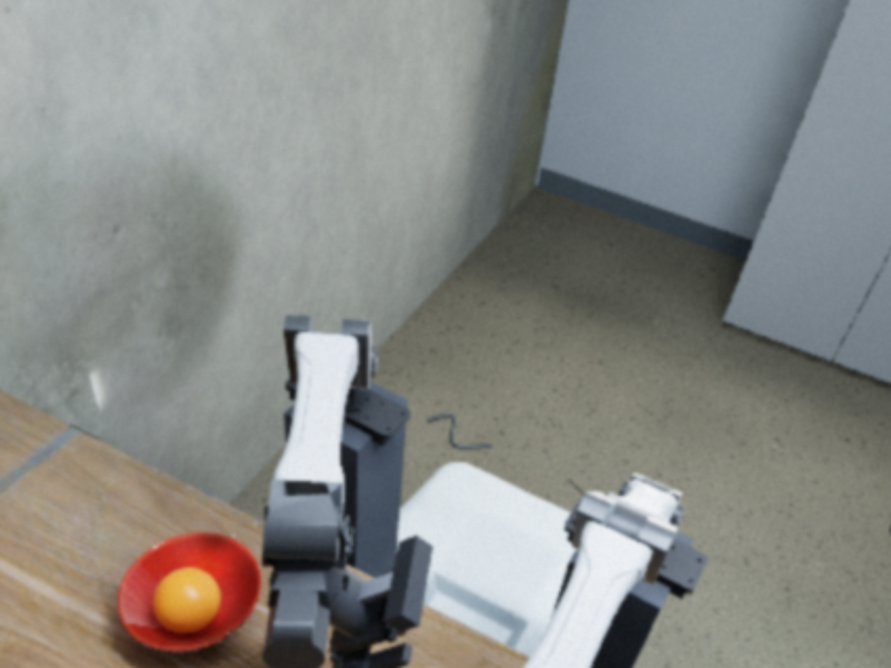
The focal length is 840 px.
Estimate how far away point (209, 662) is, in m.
1.005
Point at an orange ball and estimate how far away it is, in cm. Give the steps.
Location: (192, 601)
Edges: (187, 567), (187, 631)
Apparent size = 631 - 567 = 64 px
Physical size ≈ 7.4 cm
Distance from the camera = focal length * physical size / apparent size = 840 * 7.4 / 64 = 97.1 cm
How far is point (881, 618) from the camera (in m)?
2.226
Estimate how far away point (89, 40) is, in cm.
126.2
